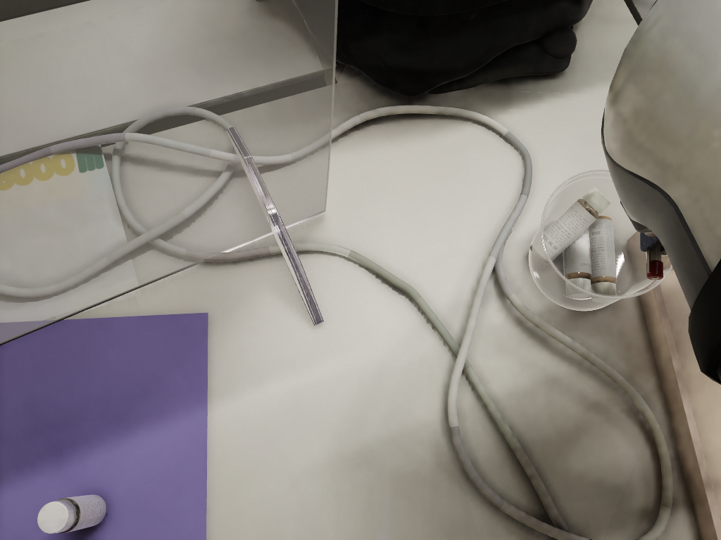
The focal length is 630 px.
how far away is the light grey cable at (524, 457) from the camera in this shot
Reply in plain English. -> It's about 0.531 meters away.
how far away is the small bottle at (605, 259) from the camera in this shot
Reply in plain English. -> It's about 0.570 meters away.
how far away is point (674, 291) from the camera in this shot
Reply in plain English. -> It's about 0.587 meters away.
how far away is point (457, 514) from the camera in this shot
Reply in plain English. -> It's about 0.524 meters away.
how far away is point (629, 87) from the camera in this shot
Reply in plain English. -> It's about 0.201 meters away.
